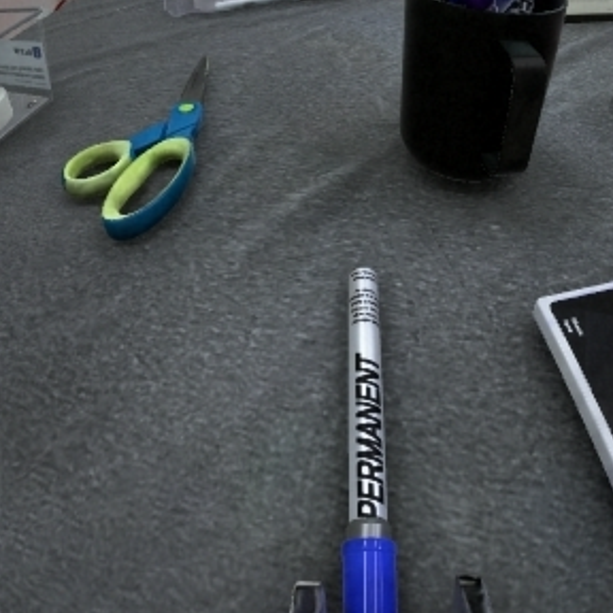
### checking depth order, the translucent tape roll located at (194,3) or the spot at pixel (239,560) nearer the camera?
The spot at pixel (239,560).

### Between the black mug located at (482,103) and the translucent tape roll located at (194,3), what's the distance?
Approximately 0.362 m.

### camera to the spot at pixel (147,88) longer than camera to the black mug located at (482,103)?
Yep.

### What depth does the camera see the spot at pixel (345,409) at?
Approximately 0.201 m.

